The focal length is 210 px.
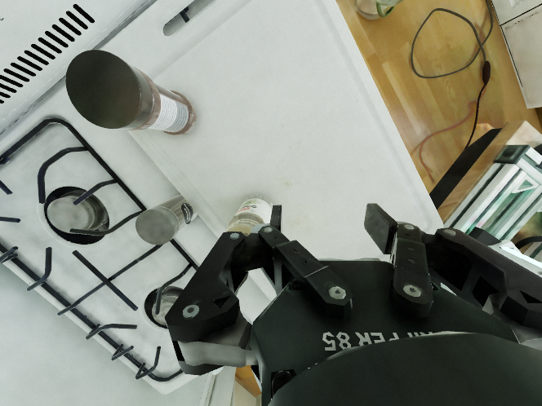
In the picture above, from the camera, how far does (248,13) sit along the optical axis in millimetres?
237

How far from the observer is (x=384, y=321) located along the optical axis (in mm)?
65

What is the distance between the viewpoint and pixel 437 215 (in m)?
0.294

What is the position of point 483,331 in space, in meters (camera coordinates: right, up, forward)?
(0.065, -0.039, 0.060)

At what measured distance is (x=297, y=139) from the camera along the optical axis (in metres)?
0.270

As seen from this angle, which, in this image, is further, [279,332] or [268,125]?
[268,125]

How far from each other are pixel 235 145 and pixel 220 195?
0.229 feet

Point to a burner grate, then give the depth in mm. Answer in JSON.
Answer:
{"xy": [80, 257], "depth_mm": 332}

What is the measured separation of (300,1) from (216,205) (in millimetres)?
260

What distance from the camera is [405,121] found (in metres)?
1.161

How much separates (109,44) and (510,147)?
0.647 metres

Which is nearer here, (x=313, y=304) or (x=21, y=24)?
(x=313, y=304)

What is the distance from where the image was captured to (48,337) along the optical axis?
15.49 inches

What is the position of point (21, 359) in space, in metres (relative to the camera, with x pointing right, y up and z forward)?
(-0.391, -0.248, 0.354)

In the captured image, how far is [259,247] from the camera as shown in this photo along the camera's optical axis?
0.376 ft

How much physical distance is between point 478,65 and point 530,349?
5.588 feet

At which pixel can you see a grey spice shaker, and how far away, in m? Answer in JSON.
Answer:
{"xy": [171, 204], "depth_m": 0.274}

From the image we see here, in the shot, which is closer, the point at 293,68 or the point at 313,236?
the point at 293,68

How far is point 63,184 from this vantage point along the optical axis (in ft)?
1.162
